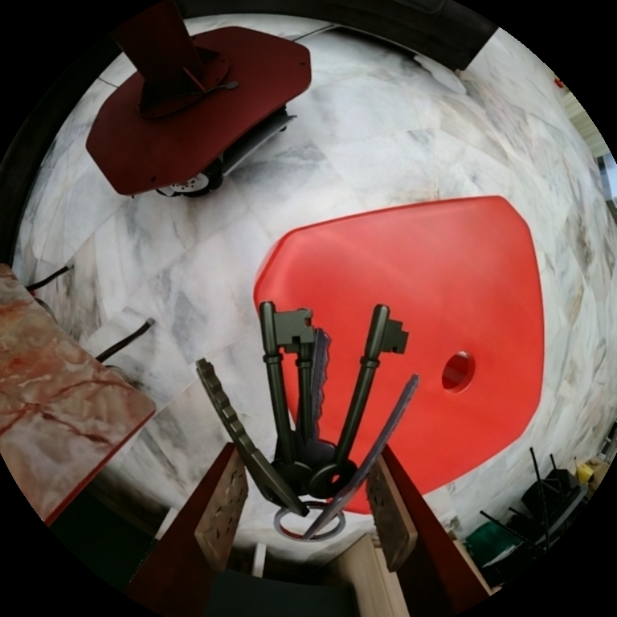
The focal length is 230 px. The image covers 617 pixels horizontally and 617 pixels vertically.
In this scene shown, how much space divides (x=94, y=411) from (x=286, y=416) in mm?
415

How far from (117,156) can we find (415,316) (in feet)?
2.08

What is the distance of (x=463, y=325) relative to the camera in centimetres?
15.6

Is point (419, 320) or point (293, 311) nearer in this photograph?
point (293, 311)

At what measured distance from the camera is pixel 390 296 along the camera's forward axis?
153mm

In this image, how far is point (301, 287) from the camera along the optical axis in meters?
0.15

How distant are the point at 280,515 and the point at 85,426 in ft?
1.22

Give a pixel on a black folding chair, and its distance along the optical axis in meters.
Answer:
(531, 451), 0.651 meters

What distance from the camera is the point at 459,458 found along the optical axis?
166 millimetres

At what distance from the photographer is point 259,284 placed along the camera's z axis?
0.15 meters

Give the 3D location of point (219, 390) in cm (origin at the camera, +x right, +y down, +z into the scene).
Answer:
(-2.4, 2.3, 5.9)

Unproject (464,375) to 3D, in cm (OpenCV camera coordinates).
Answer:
(30.1, 12.9, 37.0)

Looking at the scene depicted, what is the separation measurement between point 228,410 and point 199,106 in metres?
0.56

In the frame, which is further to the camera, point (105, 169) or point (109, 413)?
point (105, 169)

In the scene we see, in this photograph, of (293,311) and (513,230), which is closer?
(293,311)

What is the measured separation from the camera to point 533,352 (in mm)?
161

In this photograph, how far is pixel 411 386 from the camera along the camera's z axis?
49 millimetres

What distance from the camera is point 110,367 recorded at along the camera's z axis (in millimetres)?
444
